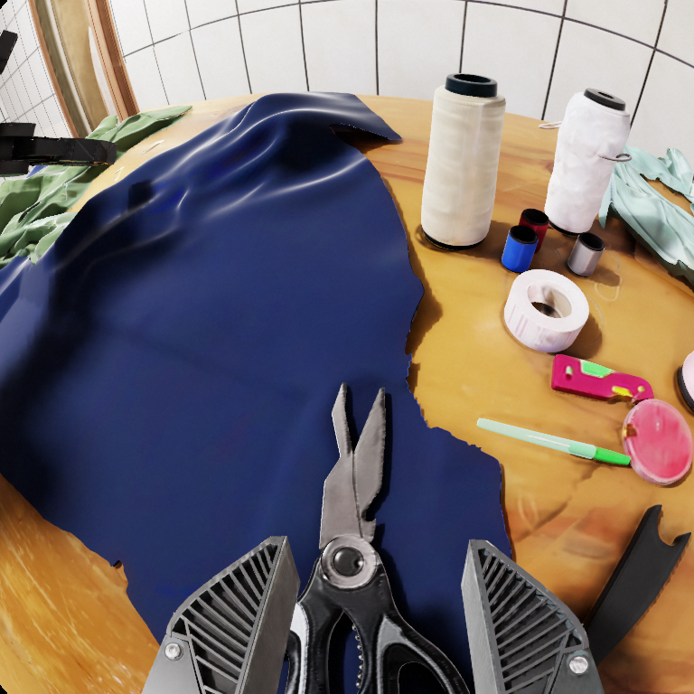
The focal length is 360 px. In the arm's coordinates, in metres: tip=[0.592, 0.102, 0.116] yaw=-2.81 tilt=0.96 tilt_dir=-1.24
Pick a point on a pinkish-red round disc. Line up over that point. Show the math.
Pinkish-red round disc: at (662, 448)
Spot straight below the gripper: (396, 556)
Gap right in the image ≈ 0.158 m
Gap up in the image ≈ 0.042 m
Image right, in the arm's axes = (cos(yaw), sin(yaw)) = (cos(-2.81), sin(-2.81)) = (-0.946, -0.326)
Image up, in the arm's axes = (-sin(yaw), cos(yaw)) = (0.326, -0.946)
Move = gap right × image right + gap up × image up = 0.158 × (-0.946, -0.326) + 0.042 × (0.326, -0.946) = (-0.136, -0.091) m
Goal = tip + move = (0.592, 0.102) + (-0.136, -0.091) = (0.456, 0.011) m
Distance to move = √((-0.136)² + (-0.091)²) = 0.164 m
Lined up before the move (within 0.02 m)? 0.164 ≥ 0.02, so no
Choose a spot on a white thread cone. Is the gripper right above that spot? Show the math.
White thread cone: at (577, 202)
Spot straight below the gripper: (396, 556)
Gap right in the image ≈ 0.148 m
Gap up in the image ≈ 0.239 m
Image right, in the arm's axes = (cos(yaw), sin(yaw)) = (cos(-2.81), sin(-2.81)) = (-0.946, -0.326)
Image up, in the arm's axes = (-sin(yaw), cos(yaw)) = (0.326, -0.946)
Move = gap right × image right + gap up × image up = 0.148 × (-0.946, -0.326) + 0.239 × (0.326, -0.946) = (-0.062, -0.274) m
Goal = tip + move = (0.592, 0.102) + (-0.062, -0.274) = (0.530, -0.172) m
Distance to move = √((-0.062)² + (-0.274)²) = 0.281 m
Lined up (within 0.02 m)? 0.281 ≥ 0.02, so no
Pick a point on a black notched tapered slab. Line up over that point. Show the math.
Black notched tapered slab: at (650, 565)
Spot straight below the gripper: (396, 556)
Gap right in the image ≈ 0.131 m
Gap up in the image ≈ -0.023 m
Image right, in the arm's axes = (cos(yaw), sin(yaw)) = (cos(-2.81), sin(-2.81)) = (-0.946, -0.326)
Image up, in the arm's axes = (-sin(yaw), cos(yaw)) = (0.326, -0.946)
Move = gap right × image right + gap up × image up = 0.131 × (-0.946, -0.326) + (-0.023) × (0.326, -0.946) = (-0.131, -0.021) m
Goal = tip + move = (0.592, 0.102) + (-0.131, -0.021) = (0.461, 0.081) m
Distance to move = √((-0.131)² + (-0.021)²) = 0.133 m
Lined up before the move (within 0.02 m)? 0.133 ≥ 0.02, so no
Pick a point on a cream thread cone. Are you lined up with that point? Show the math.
Cream thread cone: at (453, 186)
Spot straight below the gripper: (396, 556)
Gap right in the image ≈ 0.038 m
Gap up in the image ≈ 0.213 m
Image right, in the arm's axes = (cos(yaw), sin(yaw)) = (cos(-2.81), sin(-2.81)) = (-0.946, -0.326)
Image up, in the arm's axes = (-sin(yaw), cos(yaw)) = (0.326, -0.946)
Move = gap right × image right + gap up × image up = 0.038 × (-0.946, -0.326) + 0.213 × (0.326, -0.946) = (0.033, -0.214) m
Goal = tip + move = (0.592, 0.102) + (0.033, -0.214) = (0.625, -0.112) m
Distance to move = √(0.033² + (-0.214)²) = 0.217 m
Lined up (within 0.02 m)? 0.217 ≥ 0.02, so no
